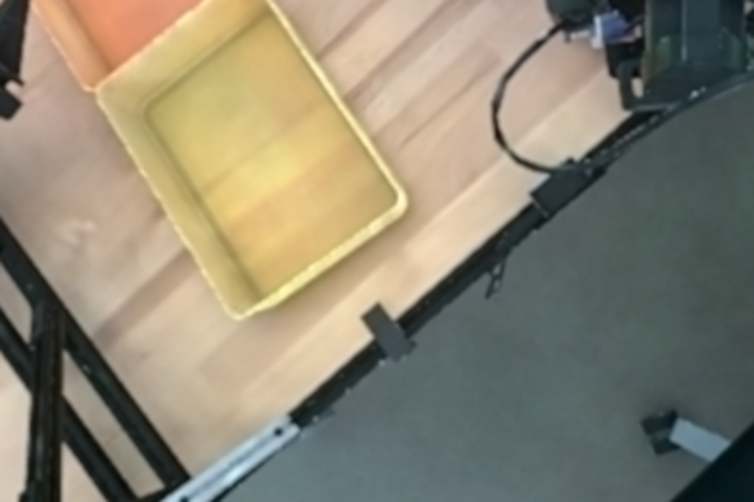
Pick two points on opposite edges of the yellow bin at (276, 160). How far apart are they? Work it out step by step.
Real size ≈ 18.8 cm
Edges: (161, 204), (333, 87)
Size in the image = √((333 - 161)² + (204 - 87)²) = 208 px
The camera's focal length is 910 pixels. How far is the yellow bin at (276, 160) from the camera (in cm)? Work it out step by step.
Distance from the camera = focal length × real size / size in the image = 910 × 18.8 / 208 = 82.2 cm
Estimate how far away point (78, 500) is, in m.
0.874
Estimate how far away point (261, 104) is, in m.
0.844
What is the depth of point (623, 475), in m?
1.536
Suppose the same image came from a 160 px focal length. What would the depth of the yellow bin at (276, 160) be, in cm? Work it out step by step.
Distance from the camera = focal length × real size / size in the image = 160 × 18.8 / 208 = 14.5 cm
